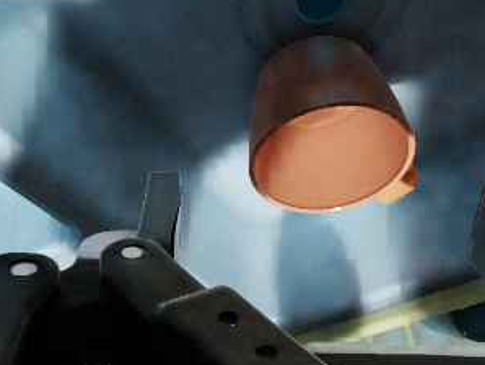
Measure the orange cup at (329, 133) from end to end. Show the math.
True size ≈ 6.6 cm
Endpoints: (321, 35), (336, 211)
Size in pixels = √((336 − 321)² + (211 − 35)²) = 177 px
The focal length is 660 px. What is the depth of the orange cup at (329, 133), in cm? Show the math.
Distance from the camera = focal length × true size / size in pixels = 660 × 6.6 / 177 = 24.6 cm
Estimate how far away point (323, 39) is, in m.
0.24
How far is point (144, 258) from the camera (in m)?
0.12
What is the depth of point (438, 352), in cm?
10.2
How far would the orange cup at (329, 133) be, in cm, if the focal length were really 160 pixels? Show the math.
Distance from the camera = focal length × true size / size in pixels = 160 × 6.6 / 177 = 6.0 cm
